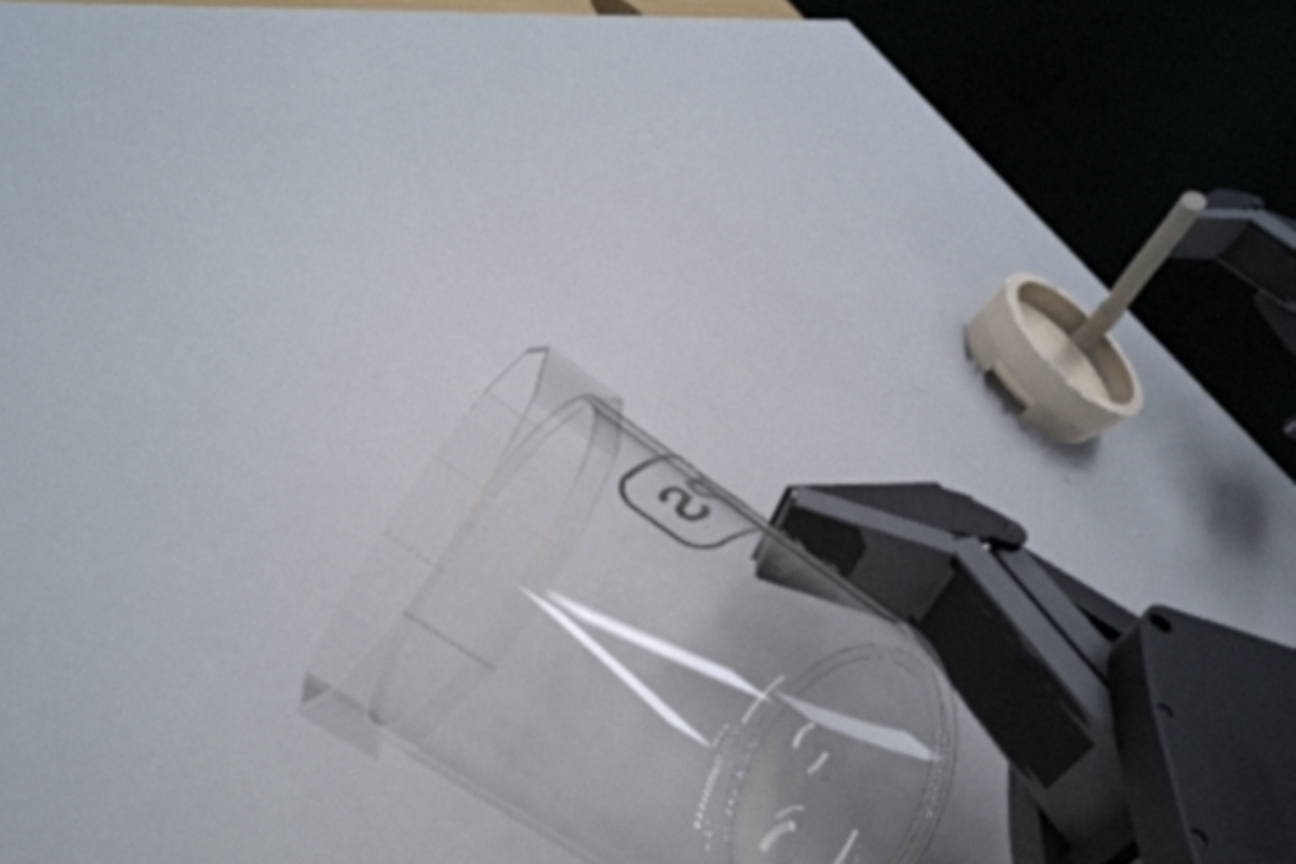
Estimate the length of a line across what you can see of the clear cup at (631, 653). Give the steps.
True size ≈ 11.9 cm
Edges: (394, 511), (933, 835)
Size in pixels = sqrt((933 - 394)^2 + (835 - 511)^2) = 629 px
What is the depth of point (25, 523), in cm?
17.7
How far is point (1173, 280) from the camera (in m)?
1.421
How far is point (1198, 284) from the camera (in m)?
1.414
